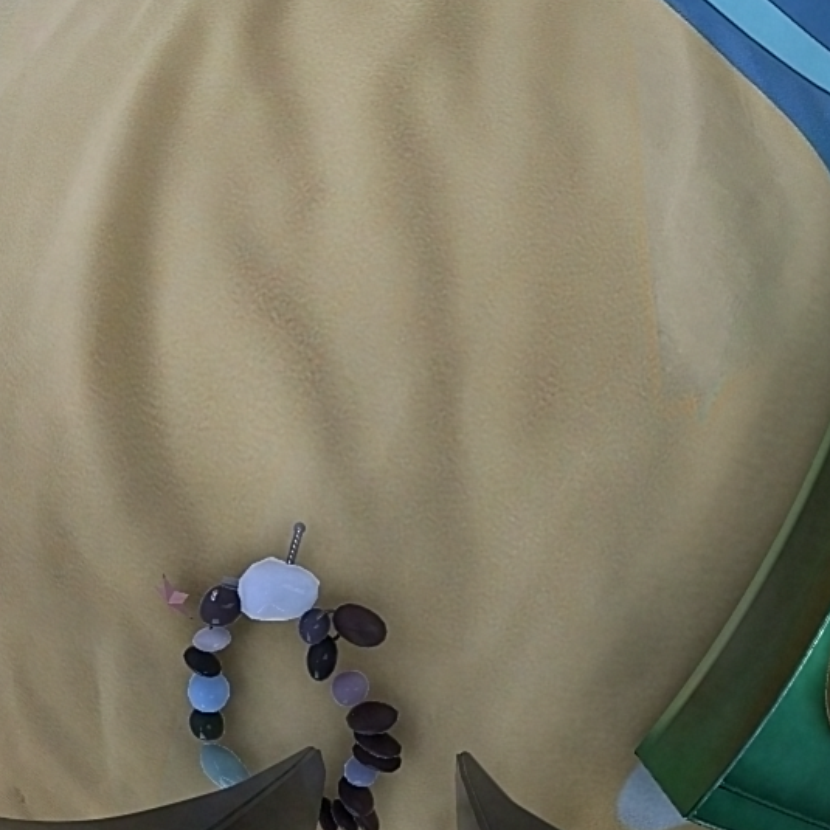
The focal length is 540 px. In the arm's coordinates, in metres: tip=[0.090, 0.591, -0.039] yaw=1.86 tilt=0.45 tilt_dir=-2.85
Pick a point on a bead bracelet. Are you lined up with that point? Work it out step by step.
Bead bracelet: at (298, 593)
Going straight down, the gripper lands at: (390, 750)
Error right in the picture ≈ -0.019 m
Error up in the picture ≈ 0.040 m
Picture right, in the arm's axes = (cos(yaw), sin(yaw)) = (cos(1.86), sin(1.86)) = (-0.285, 0.958)
Picture up, in the arm's axes = (-sin(yaw), cos(yaw)) = (-0.958, -0.285)
Move = error right × picture right + error up × picture up = -0.019 × (-0.285, 0.958) + 0.040 × (-0.958, -0.285) = (-0.033, -0.030) m
Goal = tip + move = (0.090, 0.591) + (-0.033, -0.030) = (0.057, 0.561) m
Distance to move = √((-0.033)² + (-0.030)²) = 0.045 m
Lined up (within 0.02 m)? 0.045 ≥ 0.02, so no
